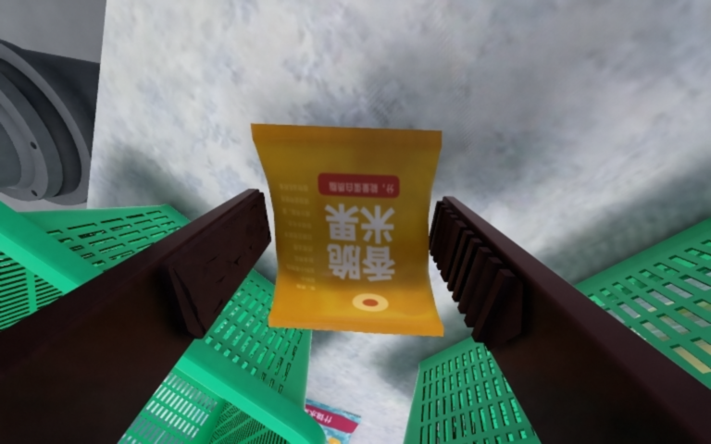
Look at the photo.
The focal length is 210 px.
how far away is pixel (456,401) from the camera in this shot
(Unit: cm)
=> 15.4 cm.
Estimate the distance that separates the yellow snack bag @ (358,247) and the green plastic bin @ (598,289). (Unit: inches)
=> 7.0 in.
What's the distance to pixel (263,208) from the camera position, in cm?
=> 7.7 cm.
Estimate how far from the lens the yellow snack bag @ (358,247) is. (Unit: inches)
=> 2.6 in.
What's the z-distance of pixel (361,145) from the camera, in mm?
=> 70 mm.
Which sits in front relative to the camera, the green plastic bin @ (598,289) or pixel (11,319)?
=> The green plastic bin @ (598,289).
